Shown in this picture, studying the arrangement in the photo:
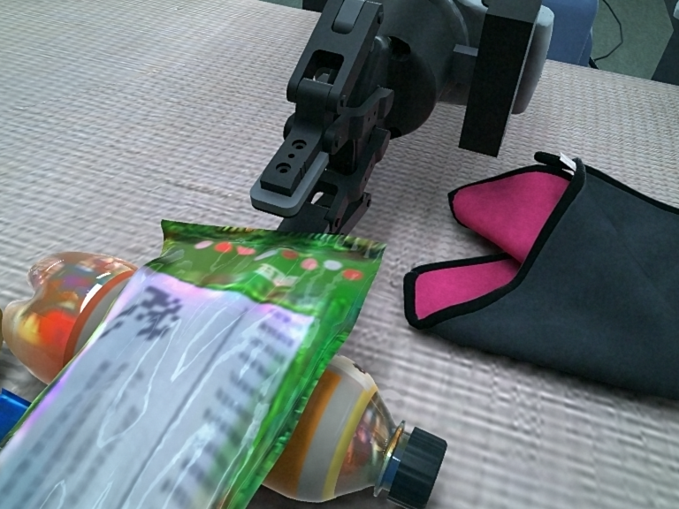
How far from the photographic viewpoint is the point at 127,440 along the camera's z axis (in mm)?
199

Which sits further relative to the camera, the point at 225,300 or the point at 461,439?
the point at 461,439

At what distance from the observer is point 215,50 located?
1.966 feet

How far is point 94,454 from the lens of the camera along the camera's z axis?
19.6 centimetres

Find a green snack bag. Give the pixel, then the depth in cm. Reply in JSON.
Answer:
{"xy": [173, 390], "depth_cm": 20.9}

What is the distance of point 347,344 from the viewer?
33.3 centimetres

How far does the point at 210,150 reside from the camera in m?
0.465

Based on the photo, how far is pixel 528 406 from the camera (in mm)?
312

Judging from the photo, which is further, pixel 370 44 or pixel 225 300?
pixel 370 44

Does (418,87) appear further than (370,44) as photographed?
Yes

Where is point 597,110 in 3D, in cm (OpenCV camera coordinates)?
(25.0, -14.0, 57.5)

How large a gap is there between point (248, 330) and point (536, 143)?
37.8cm

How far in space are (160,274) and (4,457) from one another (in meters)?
0.084

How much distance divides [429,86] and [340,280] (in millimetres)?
137

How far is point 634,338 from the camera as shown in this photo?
0.310 meters

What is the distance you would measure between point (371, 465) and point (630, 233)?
23.2cm

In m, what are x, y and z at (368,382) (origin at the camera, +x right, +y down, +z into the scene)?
(0.012, 0.054, 0.250)

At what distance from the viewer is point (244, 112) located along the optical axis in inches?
20.20
